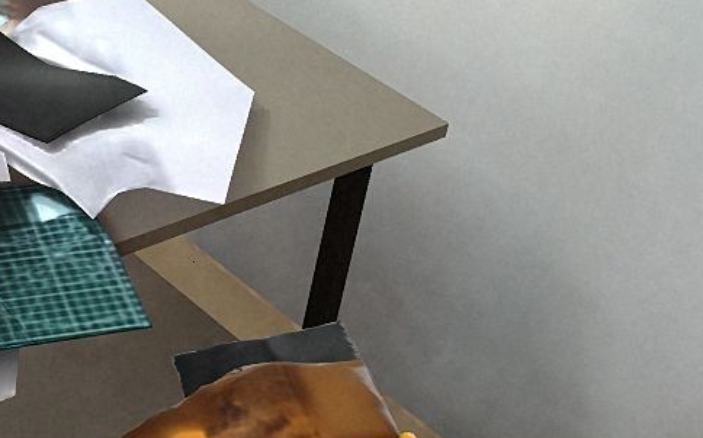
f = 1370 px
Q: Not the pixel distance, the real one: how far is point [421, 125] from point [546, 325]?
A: About 45 cm
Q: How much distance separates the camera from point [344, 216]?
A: About 156 cm
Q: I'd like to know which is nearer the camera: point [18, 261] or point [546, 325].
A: Point [18, 261]
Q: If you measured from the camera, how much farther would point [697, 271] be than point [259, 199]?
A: About 32 cm
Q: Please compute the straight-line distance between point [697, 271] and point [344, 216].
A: About 43 cm
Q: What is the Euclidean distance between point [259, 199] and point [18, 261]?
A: About 27 cm
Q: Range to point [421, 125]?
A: About 148 cm
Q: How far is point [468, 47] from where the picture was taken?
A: About 178 cm
